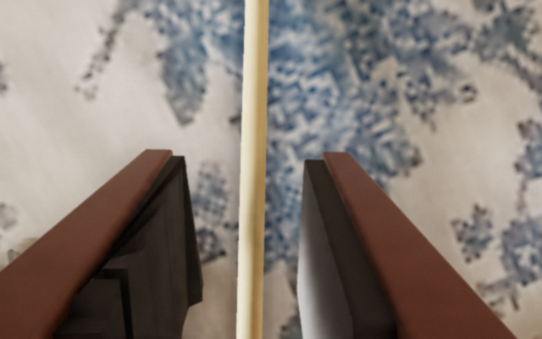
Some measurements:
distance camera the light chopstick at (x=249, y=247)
The camera is 7.2 centimeters from the light chopstick at (x=249, y=247).
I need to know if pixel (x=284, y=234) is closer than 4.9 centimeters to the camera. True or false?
false
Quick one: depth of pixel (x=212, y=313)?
Roughly 9.1 centimeters from the viewpoint.
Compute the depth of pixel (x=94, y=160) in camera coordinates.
Roughly 8.5 centimeters.
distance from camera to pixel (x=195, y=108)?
That's 8.3 centimeters.
